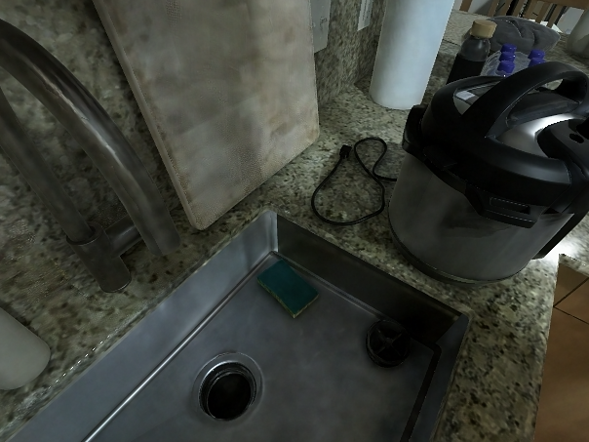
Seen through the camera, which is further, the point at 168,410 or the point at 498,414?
the point at 168,410

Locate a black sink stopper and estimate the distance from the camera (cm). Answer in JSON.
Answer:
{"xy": [380, 337], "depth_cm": 58.1}

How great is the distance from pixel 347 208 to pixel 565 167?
340 millimetres

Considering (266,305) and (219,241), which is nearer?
(219,241)

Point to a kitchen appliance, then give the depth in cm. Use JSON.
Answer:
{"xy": [481, 253], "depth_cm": 41.6}

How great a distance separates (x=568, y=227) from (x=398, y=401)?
36.1cm

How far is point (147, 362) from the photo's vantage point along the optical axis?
52.0 centimetres

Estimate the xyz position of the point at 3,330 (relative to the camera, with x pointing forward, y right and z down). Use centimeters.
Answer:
(34.1, -29.4, 11.1)

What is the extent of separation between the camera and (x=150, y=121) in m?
0.427

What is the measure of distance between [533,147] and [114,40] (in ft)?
1.558

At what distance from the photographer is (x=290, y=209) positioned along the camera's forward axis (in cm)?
60.4

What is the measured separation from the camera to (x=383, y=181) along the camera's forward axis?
66.8 centimetres

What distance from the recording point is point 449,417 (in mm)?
370

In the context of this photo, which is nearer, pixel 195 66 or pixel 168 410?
pixel 195 66

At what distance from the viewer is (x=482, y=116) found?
1.144ft

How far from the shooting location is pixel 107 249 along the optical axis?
42.9 cm

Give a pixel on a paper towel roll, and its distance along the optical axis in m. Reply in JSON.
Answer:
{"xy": [405, 55], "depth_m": 0.787}

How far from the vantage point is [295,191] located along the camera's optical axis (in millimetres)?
638

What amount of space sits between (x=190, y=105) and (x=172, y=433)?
1.581ft

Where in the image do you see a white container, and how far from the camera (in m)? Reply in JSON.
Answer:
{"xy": [6, 358], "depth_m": 0.350}

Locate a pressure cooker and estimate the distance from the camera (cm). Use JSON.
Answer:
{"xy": [531, 153], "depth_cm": 33.9}

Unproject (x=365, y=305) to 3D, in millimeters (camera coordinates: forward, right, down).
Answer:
(634, 141, 169)
